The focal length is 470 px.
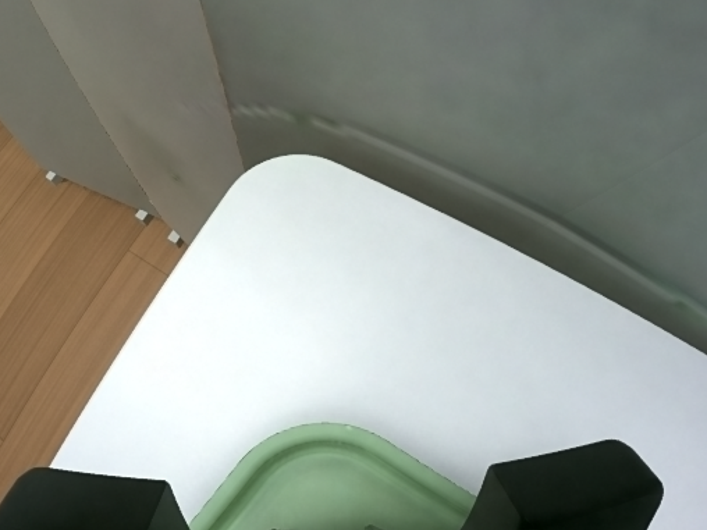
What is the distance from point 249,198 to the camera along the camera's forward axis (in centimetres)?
19.3

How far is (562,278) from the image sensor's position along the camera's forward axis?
190mm

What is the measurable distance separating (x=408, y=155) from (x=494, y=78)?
7.0 centimetres

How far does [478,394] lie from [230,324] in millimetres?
97

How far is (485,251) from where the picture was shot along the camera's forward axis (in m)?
0.192

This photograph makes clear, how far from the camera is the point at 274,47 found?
190 millimetres

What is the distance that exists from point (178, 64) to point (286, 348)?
188 millimetres

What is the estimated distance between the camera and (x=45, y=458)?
30.92 inches

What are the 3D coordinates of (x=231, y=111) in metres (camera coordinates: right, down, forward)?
(-0.069, -0.087, 0.254)

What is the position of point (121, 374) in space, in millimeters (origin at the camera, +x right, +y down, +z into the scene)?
(-88, 44, 163)

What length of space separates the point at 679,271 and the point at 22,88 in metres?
0.883

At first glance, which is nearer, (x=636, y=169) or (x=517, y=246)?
(x=636, y=169)

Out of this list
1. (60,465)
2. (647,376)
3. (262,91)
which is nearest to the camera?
(60,465)

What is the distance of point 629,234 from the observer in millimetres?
186

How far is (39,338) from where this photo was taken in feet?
2.867

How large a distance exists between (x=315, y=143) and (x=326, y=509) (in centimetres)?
17.9

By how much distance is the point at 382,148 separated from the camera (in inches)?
8.80

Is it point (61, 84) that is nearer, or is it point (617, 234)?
point (617, 234)

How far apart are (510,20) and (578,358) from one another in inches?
5.14

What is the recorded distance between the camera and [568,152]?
0.168 m

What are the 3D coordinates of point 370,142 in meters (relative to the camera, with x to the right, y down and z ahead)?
(0.009, -0.059, 0.223)

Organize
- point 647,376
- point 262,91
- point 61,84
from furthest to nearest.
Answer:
point 61,84 > point 262,91 > point 647,376

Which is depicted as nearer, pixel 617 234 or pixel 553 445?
pixel 553 445
